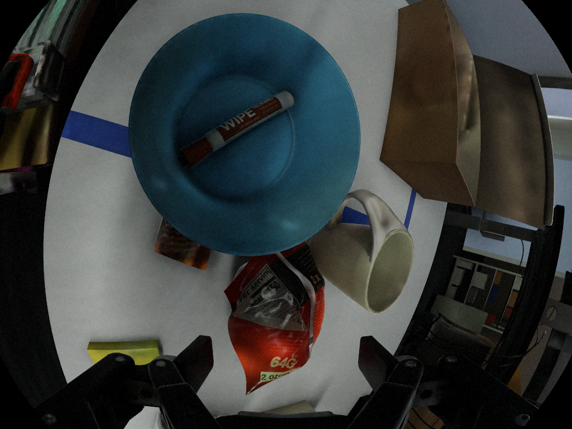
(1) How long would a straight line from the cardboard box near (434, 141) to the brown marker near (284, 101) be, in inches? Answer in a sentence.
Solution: The distance separating the cardboard box near (434, 141) and the brown marker near (284, 101) is roughly 7.9 in.
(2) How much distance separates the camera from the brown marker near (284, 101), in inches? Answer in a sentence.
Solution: The estimated depth of the brown marker near (284, 101) from the camera is 7.4 in.
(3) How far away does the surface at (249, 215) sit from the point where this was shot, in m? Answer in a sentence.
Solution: The surface at (249, 215) sits 0.176 m from the camera.
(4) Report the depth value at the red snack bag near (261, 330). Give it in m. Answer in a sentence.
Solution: The camera sees the red snack bag near (261, 330) at a depth of 0.157 m.
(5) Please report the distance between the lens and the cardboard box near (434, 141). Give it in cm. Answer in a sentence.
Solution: From the viewpoint of this photo, the cardboard box near (434, 141) is 22.9 cm away.
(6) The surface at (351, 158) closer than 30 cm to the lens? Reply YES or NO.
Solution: YES
